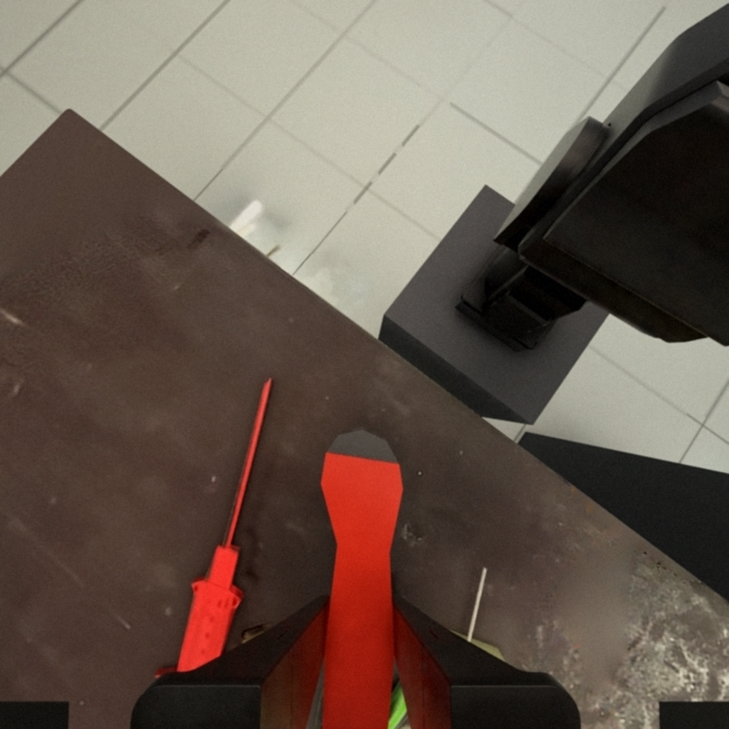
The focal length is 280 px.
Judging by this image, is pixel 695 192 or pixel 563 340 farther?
pixel 563 340

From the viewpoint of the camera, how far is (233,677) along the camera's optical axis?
6.6 cm

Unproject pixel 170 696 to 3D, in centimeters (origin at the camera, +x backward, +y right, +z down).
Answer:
(-6.4, -4.4, 7.5)

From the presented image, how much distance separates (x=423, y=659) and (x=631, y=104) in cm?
17.1

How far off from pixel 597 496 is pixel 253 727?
606 millimetres

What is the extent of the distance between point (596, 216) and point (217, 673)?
0.155 meters

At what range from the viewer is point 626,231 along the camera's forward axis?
8.1 cm

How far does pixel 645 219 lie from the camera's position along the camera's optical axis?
77 mm

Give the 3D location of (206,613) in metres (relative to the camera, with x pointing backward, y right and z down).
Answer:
(-0.188, -0.105, 0.165)

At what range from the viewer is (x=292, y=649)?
8.2cm

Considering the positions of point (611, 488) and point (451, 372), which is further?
point (611, 488)

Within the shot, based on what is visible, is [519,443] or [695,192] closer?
[695,192]

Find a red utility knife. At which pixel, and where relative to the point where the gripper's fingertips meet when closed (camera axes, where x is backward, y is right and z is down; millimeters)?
(370, 483), offset (8, 3, -58)

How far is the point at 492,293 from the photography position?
0.192 m

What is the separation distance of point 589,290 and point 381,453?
10.3 centimetres

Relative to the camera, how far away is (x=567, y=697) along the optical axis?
0.209 ft

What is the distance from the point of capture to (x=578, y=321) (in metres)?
0.222

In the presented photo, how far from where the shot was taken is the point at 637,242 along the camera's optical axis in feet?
0.267
